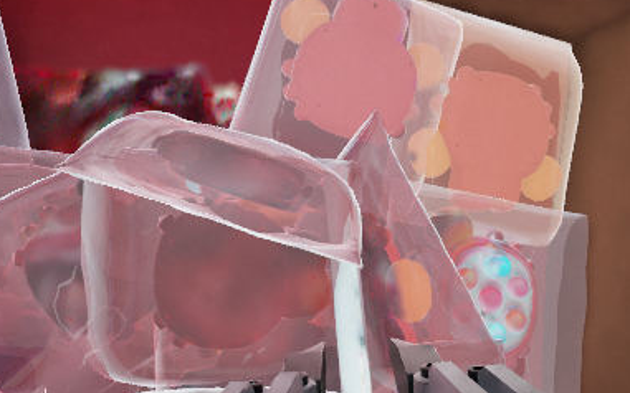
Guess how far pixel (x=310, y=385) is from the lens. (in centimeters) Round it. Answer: 16
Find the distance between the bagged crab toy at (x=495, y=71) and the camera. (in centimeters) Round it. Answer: 37
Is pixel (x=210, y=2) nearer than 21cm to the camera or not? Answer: no
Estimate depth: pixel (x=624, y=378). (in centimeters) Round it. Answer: 32
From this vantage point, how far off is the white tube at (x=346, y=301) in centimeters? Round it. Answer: 30
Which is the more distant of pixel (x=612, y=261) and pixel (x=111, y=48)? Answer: pixel (x=111, y=48)
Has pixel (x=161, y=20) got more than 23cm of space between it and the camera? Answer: yes
